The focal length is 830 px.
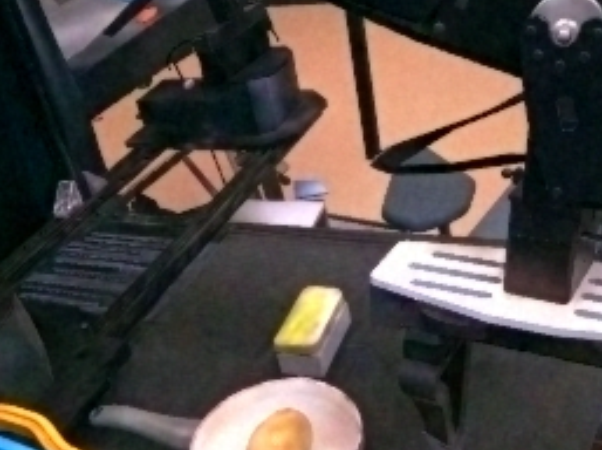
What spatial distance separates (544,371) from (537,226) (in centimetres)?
28.8

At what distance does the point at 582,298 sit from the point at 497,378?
26.0 cm

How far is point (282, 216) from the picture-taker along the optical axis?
1308 millimetres

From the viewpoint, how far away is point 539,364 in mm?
600

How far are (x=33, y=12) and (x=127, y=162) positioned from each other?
0.650ft

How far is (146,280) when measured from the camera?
0.778 meters

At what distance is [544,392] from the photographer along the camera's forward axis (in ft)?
1.880

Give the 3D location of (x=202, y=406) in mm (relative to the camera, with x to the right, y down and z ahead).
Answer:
(-76, 141, 628)

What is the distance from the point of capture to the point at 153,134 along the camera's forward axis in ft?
3.432

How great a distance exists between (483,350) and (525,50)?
36.9 centimetres

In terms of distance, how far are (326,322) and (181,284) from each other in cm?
20.0

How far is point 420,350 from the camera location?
379mm

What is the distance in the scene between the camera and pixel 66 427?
58.5 centimetres

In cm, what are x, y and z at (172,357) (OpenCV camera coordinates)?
(-10.8, 11.2, 69.0)

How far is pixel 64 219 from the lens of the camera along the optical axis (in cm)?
90.9

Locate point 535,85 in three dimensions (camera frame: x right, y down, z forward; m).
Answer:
(0.083, -0.048, 0.300)

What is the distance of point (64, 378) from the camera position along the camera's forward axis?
0.634 metres
